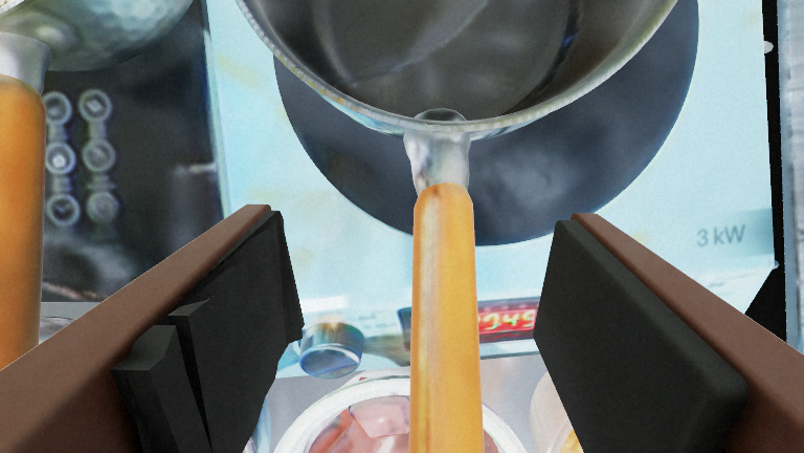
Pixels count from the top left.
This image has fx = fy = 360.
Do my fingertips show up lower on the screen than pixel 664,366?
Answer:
no
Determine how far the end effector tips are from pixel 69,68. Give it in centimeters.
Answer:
24.7 centimetres
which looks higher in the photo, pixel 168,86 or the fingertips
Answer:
pixel 168,86
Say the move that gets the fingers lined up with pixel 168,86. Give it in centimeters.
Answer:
left by 15.4 centimetres, up by 2.5 centimetres
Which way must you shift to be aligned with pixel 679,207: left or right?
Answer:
right
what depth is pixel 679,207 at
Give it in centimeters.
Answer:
21.5 centimetres
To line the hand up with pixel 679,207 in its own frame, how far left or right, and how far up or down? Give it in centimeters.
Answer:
right by 15.9 centimetres, down by 4.0 centimetres
